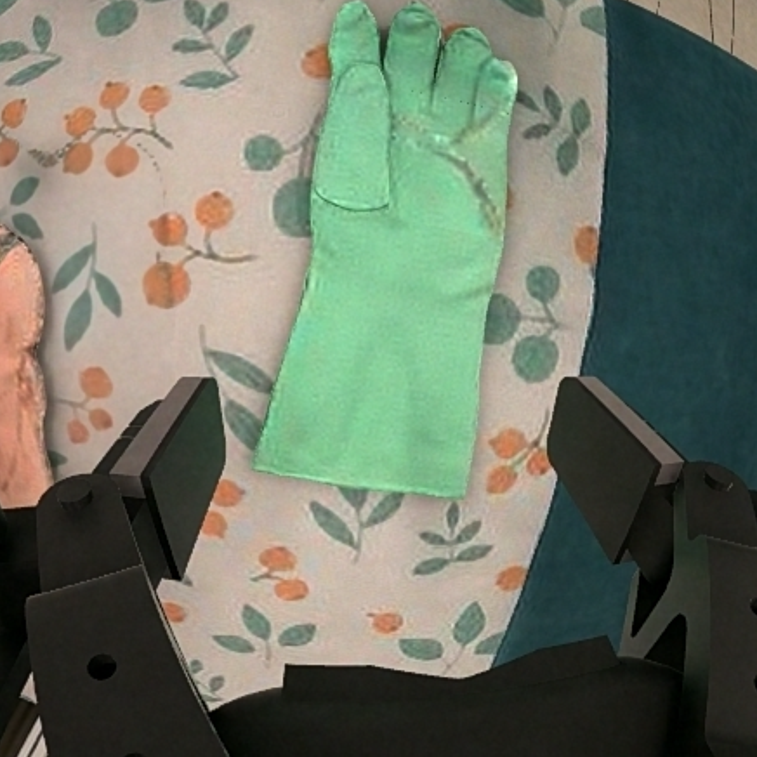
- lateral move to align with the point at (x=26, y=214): left: 8 inches
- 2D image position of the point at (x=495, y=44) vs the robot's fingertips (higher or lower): higher
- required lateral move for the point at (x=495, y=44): right
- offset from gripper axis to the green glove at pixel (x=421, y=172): right: 1 inch / up: 2 inches
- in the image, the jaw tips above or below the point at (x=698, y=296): below
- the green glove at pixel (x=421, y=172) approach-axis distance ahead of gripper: 7 inches
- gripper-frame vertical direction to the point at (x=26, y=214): up
